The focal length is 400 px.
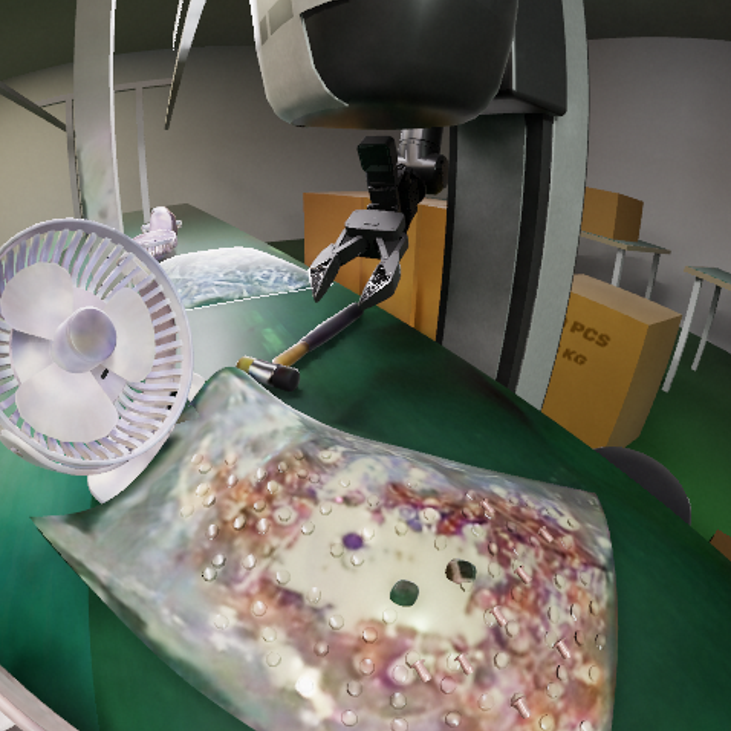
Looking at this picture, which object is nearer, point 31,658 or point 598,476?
point 31,658

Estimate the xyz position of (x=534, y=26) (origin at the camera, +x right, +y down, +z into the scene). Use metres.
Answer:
(0.160, -0.298, 0.243)

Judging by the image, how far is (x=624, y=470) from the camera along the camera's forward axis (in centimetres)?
70.5

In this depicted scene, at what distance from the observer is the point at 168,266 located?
75.4 cm

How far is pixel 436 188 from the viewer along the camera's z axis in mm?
640

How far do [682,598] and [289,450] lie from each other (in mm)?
289

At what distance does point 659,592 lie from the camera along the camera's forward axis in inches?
6.90

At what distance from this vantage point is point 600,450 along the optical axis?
77.3 cm

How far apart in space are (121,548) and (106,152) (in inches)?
15.43

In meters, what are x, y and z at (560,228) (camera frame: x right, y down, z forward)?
(0.211, -0.145, 0.376)

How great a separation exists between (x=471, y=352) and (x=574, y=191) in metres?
0.230

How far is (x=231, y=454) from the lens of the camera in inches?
9.42

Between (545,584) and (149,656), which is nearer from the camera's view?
(149,656)

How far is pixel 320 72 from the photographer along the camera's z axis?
0.221 m

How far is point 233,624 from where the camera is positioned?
0.149 m

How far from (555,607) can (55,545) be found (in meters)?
0.260

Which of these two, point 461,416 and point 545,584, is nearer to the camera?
point 545,584

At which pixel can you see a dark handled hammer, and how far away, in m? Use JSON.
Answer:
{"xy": [283, 372], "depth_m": 0.360}
